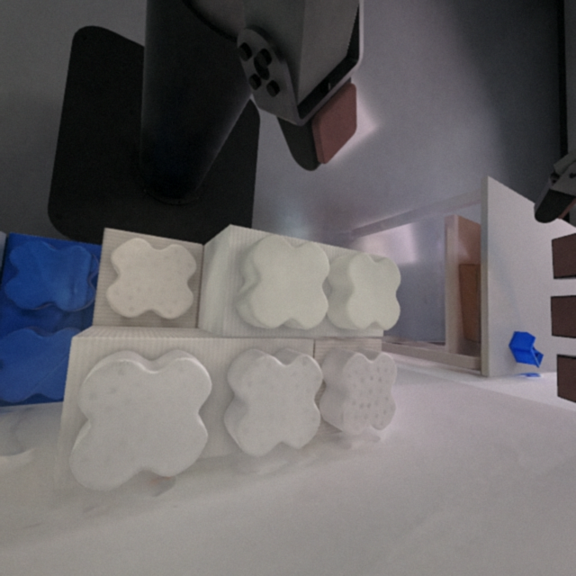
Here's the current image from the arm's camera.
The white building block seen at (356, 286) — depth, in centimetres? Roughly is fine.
41 cm
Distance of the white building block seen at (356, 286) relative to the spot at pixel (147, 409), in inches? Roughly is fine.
12 in
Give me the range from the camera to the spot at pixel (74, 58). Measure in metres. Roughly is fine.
0.70 m
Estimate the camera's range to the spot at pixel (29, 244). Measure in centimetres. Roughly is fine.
46 cm
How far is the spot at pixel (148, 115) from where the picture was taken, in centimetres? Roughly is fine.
51 cm
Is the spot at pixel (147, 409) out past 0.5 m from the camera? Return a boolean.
false
